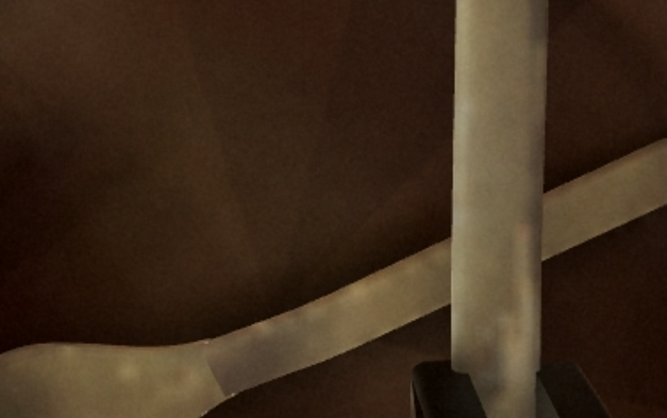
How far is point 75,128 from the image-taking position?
9.04 inches

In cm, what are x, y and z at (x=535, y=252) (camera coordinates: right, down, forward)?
(2.5, 0.5, 16.2)

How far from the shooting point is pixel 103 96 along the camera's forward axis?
0.748ft

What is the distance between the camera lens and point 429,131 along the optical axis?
0.224 meters

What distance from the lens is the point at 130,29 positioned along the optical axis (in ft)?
0.738

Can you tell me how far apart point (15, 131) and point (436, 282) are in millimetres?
82

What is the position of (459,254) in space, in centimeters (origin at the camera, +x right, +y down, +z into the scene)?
(1.6, 0.6, 16.1)

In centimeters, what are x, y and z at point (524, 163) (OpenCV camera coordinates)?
(2.4, -0.6, 16.0)

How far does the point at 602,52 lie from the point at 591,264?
0.037 meters

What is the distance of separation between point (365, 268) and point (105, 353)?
5.0 cm

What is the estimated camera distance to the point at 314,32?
0.729 feet

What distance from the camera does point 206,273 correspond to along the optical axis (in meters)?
0.233

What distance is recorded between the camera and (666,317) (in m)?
0.228

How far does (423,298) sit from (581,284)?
1.14 inches

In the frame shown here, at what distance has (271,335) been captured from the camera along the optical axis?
8.75 inches

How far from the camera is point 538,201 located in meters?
0.161
